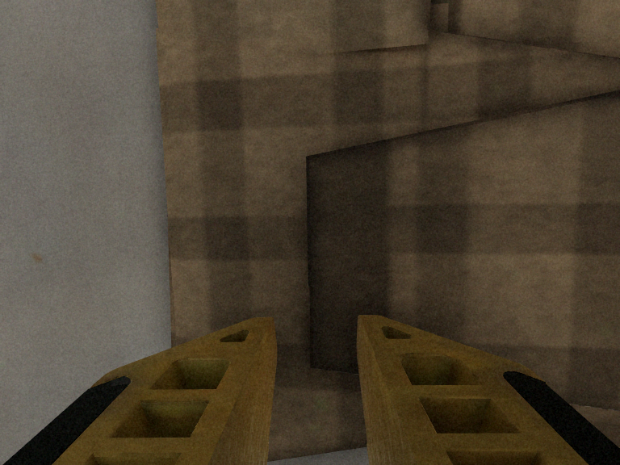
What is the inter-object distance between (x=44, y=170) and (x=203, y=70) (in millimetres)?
69

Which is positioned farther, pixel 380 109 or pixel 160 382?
pixel 380 109

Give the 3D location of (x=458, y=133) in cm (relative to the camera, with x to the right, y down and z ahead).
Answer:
(3.9, -2.6, 9.7)

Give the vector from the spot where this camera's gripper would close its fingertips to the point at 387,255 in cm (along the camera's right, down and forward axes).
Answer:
(2.0, -1.9, 1.1)

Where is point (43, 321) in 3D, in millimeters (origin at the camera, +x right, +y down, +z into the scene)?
(-98, 33, 134)

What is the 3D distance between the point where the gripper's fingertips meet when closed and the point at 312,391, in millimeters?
33

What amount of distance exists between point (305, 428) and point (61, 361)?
94 millimetres

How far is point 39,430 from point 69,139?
11.1 centimetres

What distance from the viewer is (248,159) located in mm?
109

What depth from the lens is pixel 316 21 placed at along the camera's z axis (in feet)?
0.324

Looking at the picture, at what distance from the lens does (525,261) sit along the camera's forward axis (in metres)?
0.098

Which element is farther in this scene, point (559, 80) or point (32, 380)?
point (32, 380)

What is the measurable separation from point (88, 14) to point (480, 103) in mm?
126

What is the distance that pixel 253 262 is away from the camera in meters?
0.112

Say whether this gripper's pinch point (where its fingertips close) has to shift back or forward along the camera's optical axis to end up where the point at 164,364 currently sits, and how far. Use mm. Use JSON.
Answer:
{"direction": "back", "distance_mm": 26}

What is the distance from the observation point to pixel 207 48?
10.7 cm

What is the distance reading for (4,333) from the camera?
13.7 centimetres

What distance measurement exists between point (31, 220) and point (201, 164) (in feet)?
0.234

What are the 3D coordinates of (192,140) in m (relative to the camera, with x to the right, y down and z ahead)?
(-0.036, -0.028, 0.110)

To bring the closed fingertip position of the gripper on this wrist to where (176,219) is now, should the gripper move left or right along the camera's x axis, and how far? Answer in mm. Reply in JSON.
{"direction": "left", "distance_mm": 44}

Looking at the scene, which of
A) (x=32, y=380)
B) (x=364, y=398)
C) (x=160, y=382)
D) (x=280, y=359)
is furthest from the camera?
(x=32, y=380)

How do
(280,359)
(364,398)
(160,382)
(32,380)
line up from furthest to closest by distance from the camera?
1. (32,380)
2. (280,359)
3. (364,398)
4. (160,382)

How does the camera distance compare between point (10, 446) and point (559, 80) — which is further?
point (10, 446)

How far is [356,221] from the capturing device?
10.3 cm

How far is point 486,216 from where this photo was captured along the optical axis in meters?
0.098

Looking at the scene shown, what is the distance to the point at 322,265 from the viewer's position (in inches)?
4.14

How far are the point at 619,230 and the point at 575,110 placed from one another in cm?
3.3
